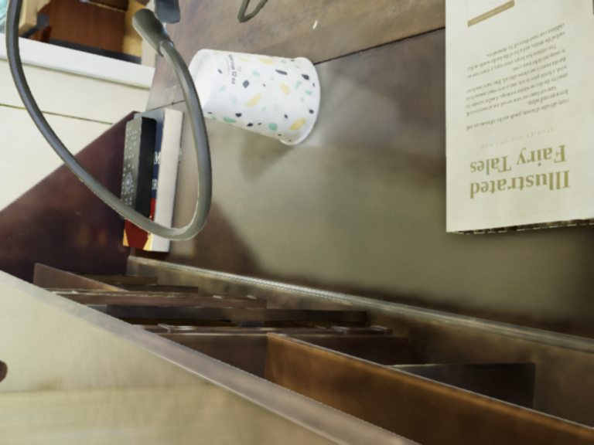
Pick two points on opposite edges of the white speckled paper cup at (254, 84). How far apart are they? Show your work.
True span ≈ 7.2 cm
Edge pixels: (250, 130), (257, 54)
Apparent span = √((257 − 250)² + (130 − 54)²) = 76 px
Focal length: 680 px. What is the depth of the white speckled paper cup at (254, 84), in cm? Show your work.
Distance from the camera = focal length × true span / apparent span = 680 × 7.2 / 76 = 64.4 cm
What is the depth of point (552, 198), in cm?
41.6
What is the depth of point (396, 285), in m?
0.555
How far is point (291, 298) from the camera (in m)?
0.671
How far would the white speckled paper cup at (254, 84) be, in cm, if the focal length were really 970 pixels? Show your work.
Distance from the camera = focal length × true span / apparent span = 970 × 7.2 / 76 = 91.9 cm
